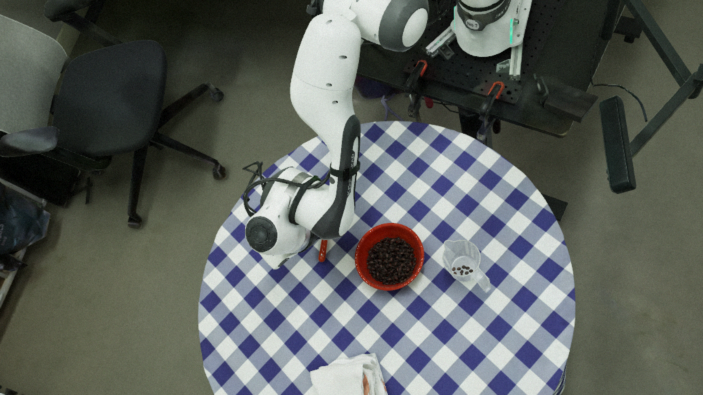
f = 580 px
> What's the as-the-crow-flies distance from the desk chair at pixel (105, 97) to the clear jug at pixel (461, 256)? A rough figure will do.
about 1.5 meters
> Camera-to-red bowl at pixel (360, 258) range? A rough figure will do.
about 1.4 meters
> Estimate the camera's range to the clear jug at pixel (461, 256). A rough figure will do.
about 1.4 meters
